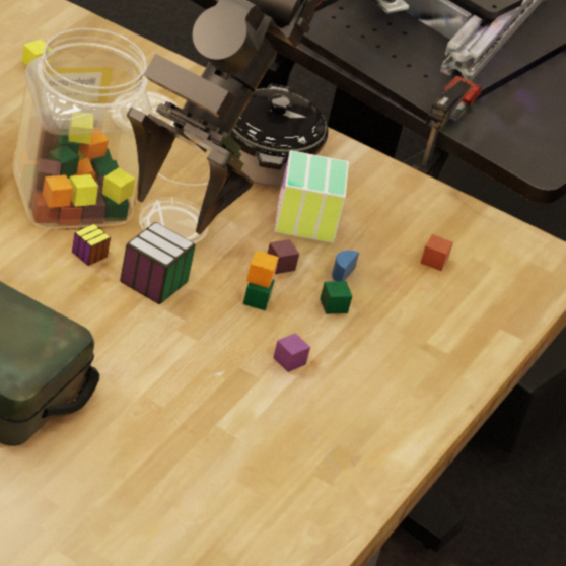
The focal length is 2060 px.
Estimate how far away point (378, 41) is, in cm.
257.0
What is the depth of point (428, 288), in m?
2.29
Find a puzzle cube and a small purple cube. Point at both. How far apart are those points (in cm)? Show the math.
Puzzle cube: pixel (142, 269), depth ~ 221.1 cm
Small purple cube: pixel (291, 351), depth ~ 215.0 cm
Difference in the image plane ~ 17.6 cm
Depth difference = 221.1 - 215.0 = 6.1 cm
Straight-line distance = sqrt(difference in the image plane**2 + depth difference**2) = sqrt(17.6**2 + 6.1**2) = 18.6 cm
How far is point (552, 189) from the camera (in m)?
2.40
